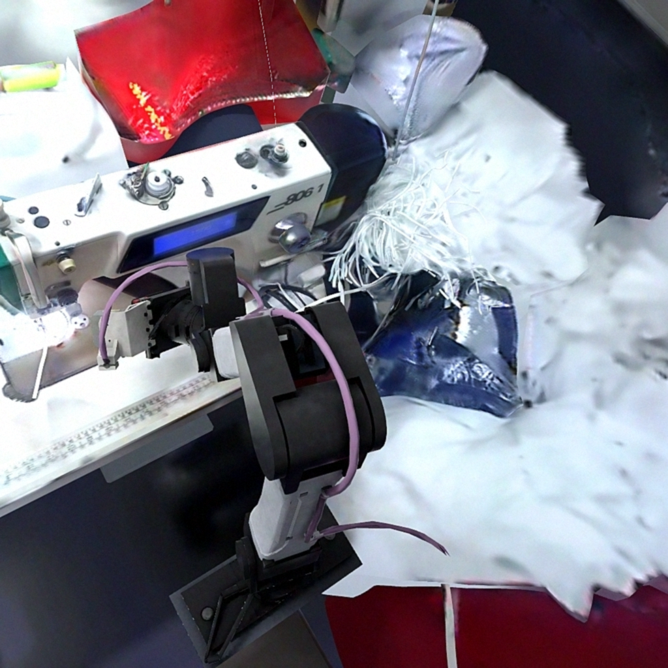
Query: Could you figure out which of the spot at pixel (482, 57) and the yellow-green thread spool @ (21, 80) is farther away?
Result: the spot at pixel (482, 57)
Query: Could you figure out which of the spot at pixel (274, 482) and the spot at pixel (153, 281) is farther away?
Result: the spot at pixel (153, 281)
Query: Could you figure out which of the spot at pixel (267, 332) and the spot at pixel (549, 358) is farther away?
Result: the spot at pixel (549, 358)
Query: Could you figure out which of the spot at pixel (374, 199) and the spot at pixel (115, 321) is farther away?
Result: the spot at pixel (374, 199)
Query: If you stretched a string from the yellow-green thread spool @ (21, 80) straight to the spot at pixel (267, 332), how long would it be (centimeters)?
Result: roughly 65.7 centimetres
